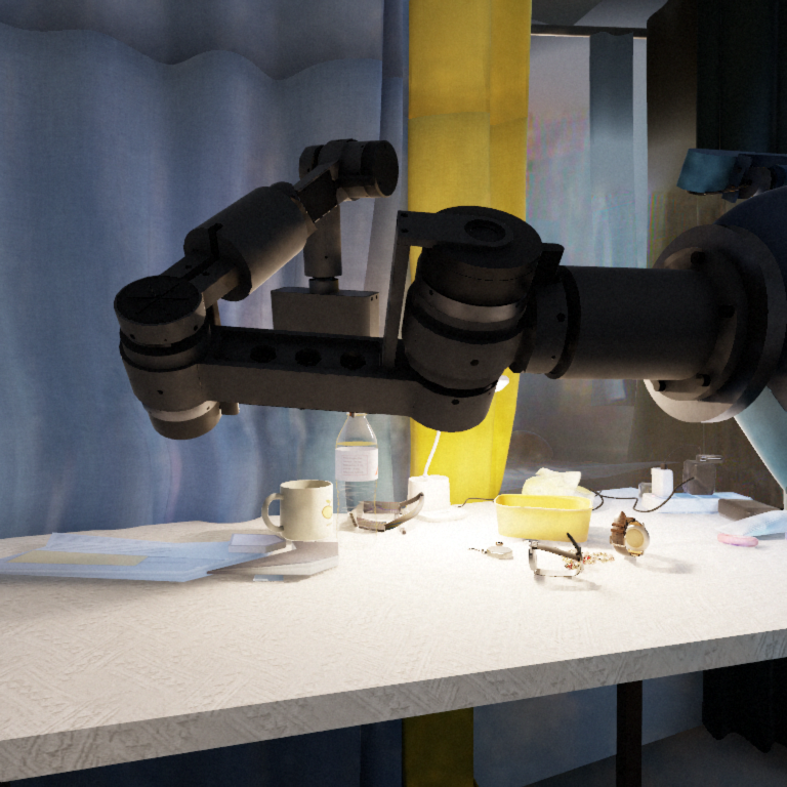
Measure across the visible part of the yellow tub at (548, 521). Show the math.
Physical size: about 15.0 cm
Edges: (496, 514), (590, 520)
Size in pixels = sqrt((590 - 496)^2 + (520 - 514)^2) = 94 px
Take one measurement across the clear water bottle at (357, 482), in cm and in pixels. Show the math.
Physical size: about 6.2 cm
Edges: (336, 482), (376, 482)
Size in pixels = 376 - 336 = 40 px
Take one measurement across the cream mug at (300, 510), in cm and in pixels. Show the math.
Physical size: about 11.6 cm
Edges: (261, 510), (333, 510)
Size in pixels = 333 - 261 = 72 px
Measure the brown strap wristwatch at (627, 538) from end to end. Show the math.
Physical size: about 5.7 cm
Edges: (620, 554), (637, 520)
Size in pixels = sqrt((637 - 620)^2 + (554 - 520)^2) = 38 px
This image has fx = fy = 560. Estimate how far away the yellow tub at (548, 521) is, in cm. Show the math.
Distance from the camera = focal length * physical size / size in pixels = 560 * 15.0 / 94 = 89.4 cm
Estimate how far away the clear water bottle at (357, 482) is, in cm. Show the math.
Distance from the camera = focal length * physical size / size in pixels = 560 * 6.2 / 40 = 86.8 cm
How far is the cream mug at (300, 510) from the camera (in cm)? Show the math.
Distance from the camera = focal length * physical size / size in pixels = 560 * 11.6 / 72 = 90.2 cm
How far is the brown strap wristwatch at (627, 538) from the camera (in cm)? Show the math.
Distance from the camera = focal length * physical size / size in pixels = 560 * 5.7 / 38 = 84.0 cm
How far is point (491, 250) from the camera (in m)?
0.382
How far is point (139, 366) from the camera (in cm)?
44.6
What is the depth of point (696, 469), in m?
1.132
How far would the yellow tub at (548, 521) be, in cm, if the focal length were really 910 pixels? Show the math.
Distance from the camera = focal length * physical size / size in pixels = 910 * 15.0 / 94 = 145.2 cm
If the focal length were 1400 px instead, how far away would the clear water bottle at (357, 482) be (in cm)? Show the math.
Distance from the camera = focal length * physical size / size in pixels = 1400 * 6.2 / 40 = 217.0 cm
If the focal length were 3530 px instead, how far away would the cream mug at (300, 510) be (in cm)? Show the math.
Distance from the camera = focal length * physical size / size in pixels = 3530 * 11.6 / 72 = 568.7 cm
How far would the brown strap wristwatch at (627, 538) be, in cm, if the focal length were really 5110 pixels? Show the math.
Distance from the camera = focal length * physical size / size in pixels = 5110 * 5.7 / 38 = 766.5 cm
